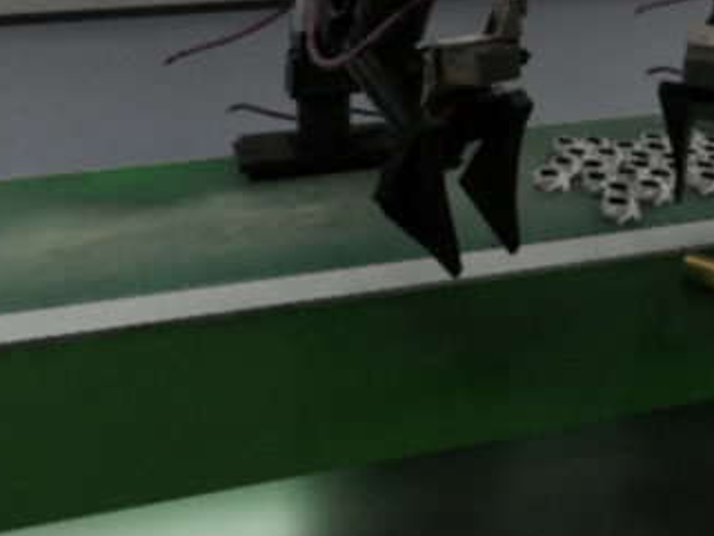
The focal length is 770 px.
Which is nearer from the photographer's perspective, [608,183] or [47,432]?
[47,432]

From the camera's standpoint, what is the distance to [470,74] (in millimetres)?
500

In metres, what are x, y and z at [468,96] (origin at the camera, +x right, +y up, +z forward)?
(0.081, 0.127, 0.553)

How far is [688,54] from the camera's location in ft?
1.809

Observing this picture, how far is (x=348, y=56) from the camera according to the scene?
0.517 metres

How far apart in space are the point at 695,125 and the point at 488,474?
2.281ft

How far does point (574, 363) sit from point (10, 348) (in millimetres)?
419

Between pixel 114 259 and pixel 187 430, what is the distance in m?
0.241

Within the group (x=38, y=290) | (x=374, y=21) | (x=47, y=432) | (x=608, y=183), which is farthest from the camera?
(x=608, y=183)

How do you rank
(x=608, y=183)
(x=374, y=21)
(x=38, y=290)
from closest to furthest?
1. (x=374, y=21)
2. (x=38, y=290)
3. (x=608, y=183)

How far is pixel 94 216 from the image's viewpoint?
2.555 feet

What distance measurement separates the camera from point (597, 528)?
0.456 metres

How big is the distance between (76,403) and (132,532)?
0.410 ft

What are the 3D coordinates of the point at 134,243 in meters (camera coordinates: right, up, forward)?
(-0.212, 0.026, 0.729)

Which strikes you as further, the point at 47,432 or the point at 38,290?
the point at 38,290

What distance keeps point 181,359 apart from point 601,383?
11.79 inches

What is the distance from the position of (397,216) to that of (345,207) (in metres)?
0.202

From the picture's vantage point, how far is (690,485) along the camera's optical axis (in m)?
0.482

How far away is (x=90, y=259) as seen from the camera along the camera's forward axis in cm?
70.3

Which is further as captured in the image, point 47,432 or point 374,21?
point 374,21

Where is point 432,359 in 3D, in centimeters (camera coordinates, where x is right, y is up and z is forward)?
(5.4, -6.2, 58.5)

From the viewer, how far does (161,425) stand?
1.723 ft

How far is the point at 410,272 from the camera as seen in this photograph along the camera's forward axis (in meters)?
0.679
